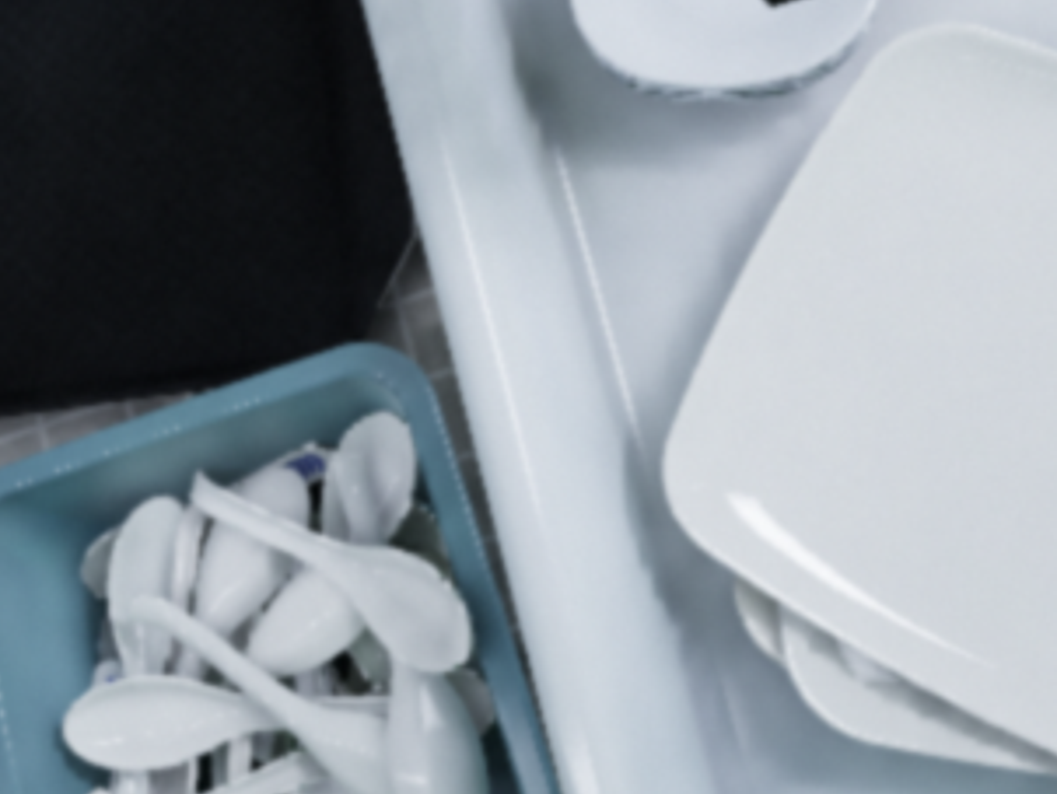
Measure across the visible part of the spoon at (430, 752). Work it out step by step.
Physical size ≈ 3.7 cm
Opposite edges: (388, 759), (482, 745)
Size in the image = sqrt((482 - 388)^2 + (759 - 745)^2) = 95 px
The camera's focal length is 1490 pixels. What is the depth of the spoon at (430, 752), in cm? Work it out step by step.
Depth = focal length * physical size / size in the image = 1490 * 3.7 / 95 = 58.0 cm
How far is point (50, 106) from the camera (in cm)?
75.5
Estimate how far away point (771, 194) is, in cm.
63.4
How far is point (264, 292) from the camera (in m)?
0.703
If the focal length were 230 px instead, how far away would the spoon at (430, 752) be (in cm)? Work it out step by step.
Depth = focal length * physical size / size in the image = 230 * 3.7 / 95 = 9.0 cm
